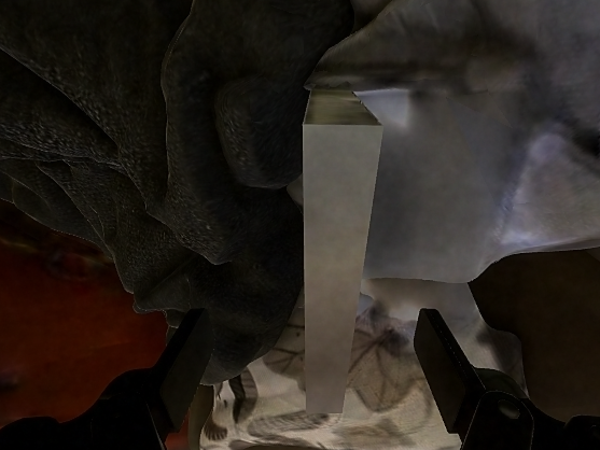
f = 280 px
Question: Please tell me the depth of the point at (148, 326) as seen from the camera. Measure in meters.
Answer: 0.697 m

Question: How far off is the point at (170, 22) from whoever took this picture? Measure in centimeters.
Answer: 20.7 cm

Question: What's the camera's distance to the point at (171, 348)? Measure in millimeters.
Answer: 91 mm

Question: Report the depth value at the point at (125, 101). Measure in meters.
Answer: 0.202 m

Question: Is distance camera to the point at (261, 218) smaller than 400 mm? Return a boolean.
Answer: true

